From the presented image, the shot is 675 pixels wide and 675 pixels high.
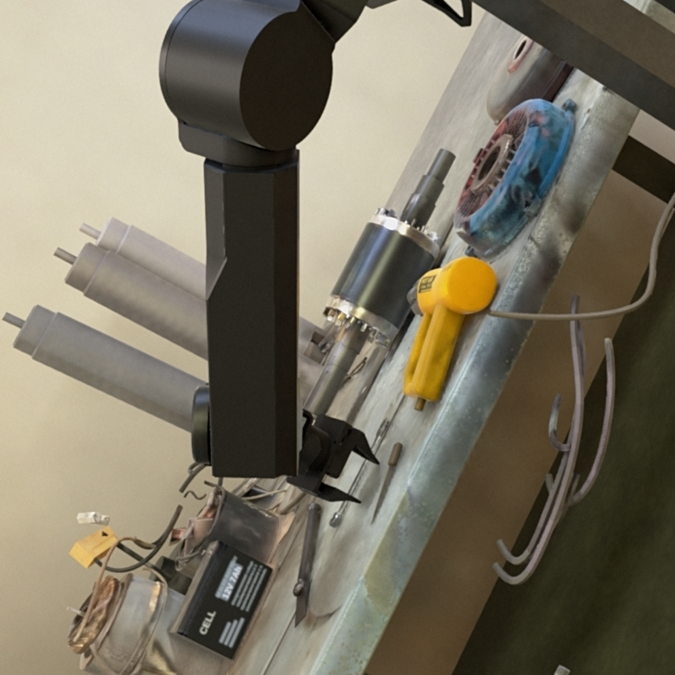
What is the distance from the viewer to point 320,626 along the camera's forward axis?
1.556 meters

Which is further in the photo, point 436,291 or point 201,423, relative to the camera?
point 436,291

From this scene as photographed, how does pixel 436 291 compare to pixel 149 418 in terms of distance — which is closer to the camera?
pixel 436 291

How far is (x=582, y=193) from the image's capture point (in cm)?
159.4

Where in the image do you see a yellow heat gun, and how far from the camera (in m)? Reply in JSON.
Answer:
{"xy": [445, 308], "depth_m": 1.598}

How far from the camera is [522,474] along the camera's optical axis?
8.876ft

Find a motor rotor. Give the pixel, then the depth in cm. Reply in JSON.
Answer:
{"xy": [379, 288], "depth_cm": 185.6}

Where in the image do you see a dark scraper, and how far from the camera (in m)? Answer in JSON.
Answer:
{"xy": [302, 599], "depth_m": 1.660}

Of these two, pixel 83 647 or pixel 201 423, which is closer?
pixel 201 423

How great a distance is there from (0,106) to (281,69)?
5.077 feet

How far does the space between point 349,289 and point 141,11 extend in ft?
3.219

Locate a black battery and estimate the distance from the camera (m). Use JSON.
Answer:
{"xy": [234, 588], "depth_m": 1.849}

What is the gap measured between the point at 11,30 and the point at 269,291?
1.557m

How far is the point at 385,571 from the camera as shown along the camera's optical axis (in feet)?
4.979

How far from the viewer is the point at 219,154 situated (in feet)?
3.580

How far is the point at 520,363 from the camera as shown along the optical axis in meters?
2.710

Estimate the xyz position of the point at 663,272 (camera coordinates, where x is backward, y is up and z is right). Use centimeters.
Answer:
(-252.7, 13.3, 67.2)

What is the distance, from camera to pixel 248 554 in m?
1.933

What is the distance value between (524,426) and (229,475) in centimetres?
157.4

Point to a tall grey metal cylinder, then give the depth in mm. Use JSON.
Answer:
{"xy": [133, 292], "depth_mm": 2073}

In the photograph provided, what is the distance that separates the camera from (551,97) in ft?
5.829

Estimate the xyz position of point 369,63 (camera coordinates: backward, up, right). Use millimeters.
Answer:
(-2639, 590, 69)
